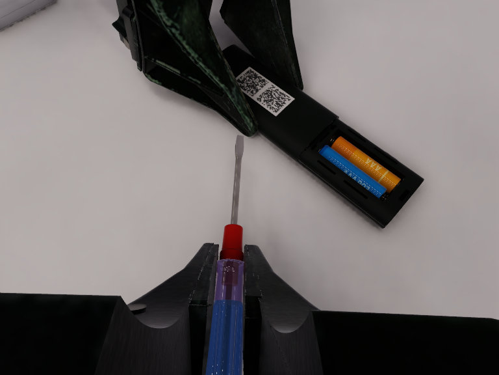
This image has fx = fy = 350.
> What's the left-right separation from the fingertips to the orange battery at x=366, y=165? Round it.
Right: 7 cm.
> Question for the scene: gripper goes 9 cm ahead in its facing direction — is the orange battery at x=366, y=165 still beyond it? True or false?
False.
